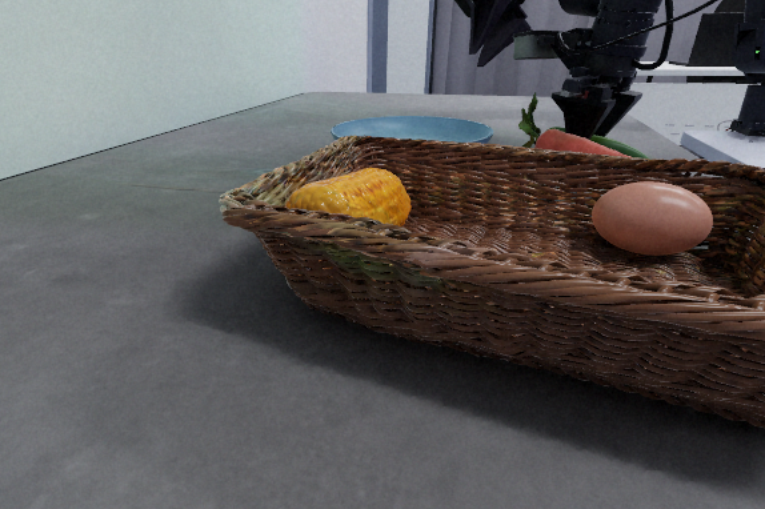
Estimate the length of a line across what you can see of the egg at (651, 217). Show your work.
Real span ≈ 4.2 cm
Edges: (648, 254), (655, 182)
Apparent span = √((655 - 648)² + (254 - 182)²) = 72 px
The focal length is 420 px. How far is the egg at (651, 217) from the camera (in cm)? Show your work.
Depth = focal length × real span / apparent span = 420 × 4.2 / 72 = 24.5 cm
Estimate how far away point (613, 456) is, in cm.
15.5
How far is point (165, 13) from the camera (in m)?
0.689
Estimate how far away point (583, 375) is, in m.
0.188
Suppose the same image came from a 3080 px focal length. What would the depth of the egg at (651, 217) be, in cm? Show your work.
Depth = focal length × real span / apparent span = 3080 × 4.2 / 72 = 179.7 cm
